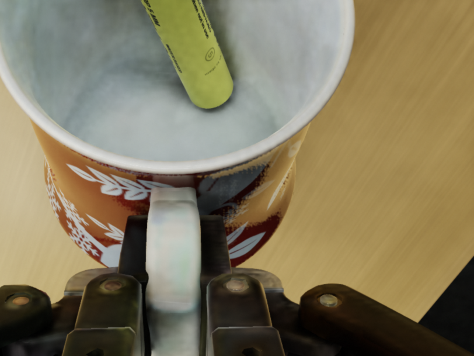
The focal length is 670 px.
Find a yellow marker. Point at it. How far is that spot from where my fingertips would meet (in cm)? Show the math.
Where the fingertips would meet: pixel (174, 247), depth ≈ 18.5 cm
Yellow marker: pixel (180, 43), depth ≈ 21.7 cm
Ahead = object depth − fingertip depth = 21.7 − 18.5 = 3.2 cm
Right of the fingertips ≈ 0.2 cm
Down from the fingertips ≈ -6.5 cm
Total distance = √(ahead² + right² + down²) = √(3.2² + 0.2² + (-6.5)²) = 7.2 cm
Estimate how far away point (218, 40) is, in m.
0.238
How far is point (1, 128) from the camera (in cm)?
30.6
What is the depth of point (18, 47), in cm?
17.5
